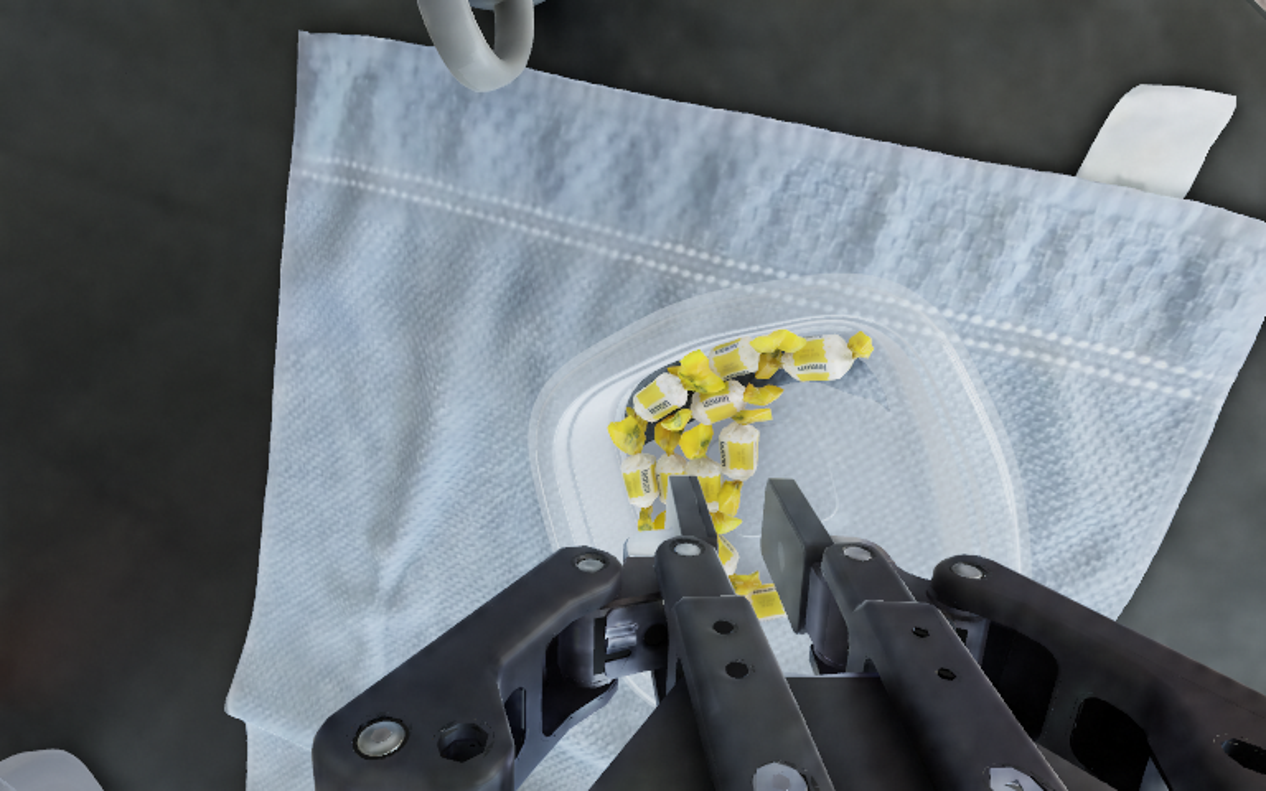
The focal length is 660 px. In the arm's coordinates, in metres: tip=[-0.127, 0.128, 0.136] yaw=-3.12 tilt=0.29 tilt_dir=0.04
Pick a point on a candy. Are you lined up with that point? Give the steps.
Candy: pixel (651, 404)
Where the gripper would land: (763, 393)
Gap right in the picture ≈ -0.046 m
Gap up in the picture ≈ -0.009 m
Picture right, in the arm's axes = (cos(yaw), sin(yaw)) = (cos(-3.12), sin(-3.12)) = (-1.000, -0.022)
Picture up, in the arm's axes = (-sin(yaw), cos(yaw)) = (0.022, -1.000)
Move = gap right × picture right + gap up × picture up = -0.046 × (-1.000, -0.022) + (-0.009) × (0.022, -1.000) = (0.046, 0.010) m
Goal = tip + move = (-0.127, 0.128) + (0.046, 0.010) = (-0.081, 0.138) m
Length of the move = √(0.046² + 0.010²) = 0.047 m
Lined up (within 0.02 m)? 0.047 ≥ 0.02, so no
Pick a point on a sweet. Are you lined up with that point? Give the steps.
Sweet: pixel (742, 457)
Where the gripper would land: (763, 393)
Gap right in the picture ≈ -0.006 m
Gap up in the picture ≈ -0.027 m
Picture right, in the arm's axes = (cos(yaw), sin(yaw)) = (cos(-3.12), sin(-3.12)) = (-1.000, -0.022)
Picture up, in the arm's axes = (-sin(yaw), cos(yaw)) = (0.022, -1.000)
Move = gap right × picture right + gap up × picture up = -0.006 × (-1.000, -0.022) + (-0.027) × (0.022, -1.000) = (0.005, 0.027) m
Goal = tip + move = (-0.127, 0.128) + (0.005, 0.027) = (-0.122, 0.155) m
Length of the move = √(0.005² + 0.027²) = 0.027 m
Lined up (within 0.02 m)? 0.027 ≥ 0.02, so no
